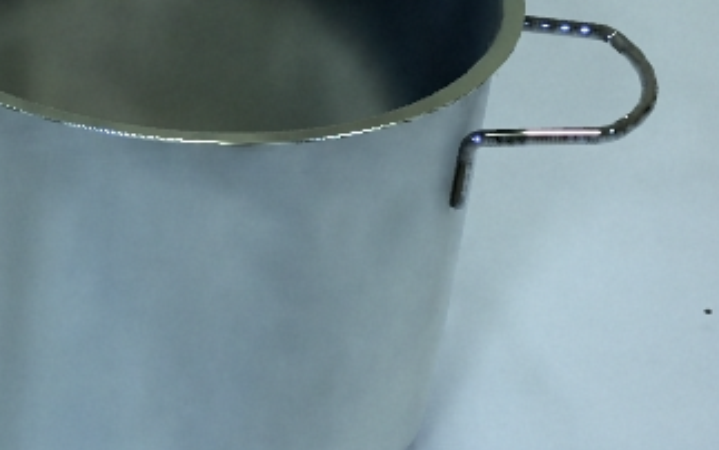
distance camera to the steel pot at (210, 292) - 0.39 m
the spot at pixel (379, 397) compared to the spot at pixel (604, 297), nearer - the spot at pixel (379, 397)
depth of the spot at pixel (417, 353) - 0.42 m
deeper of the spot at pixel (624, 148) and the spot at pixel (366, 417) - the spot at pixel (624, 148)
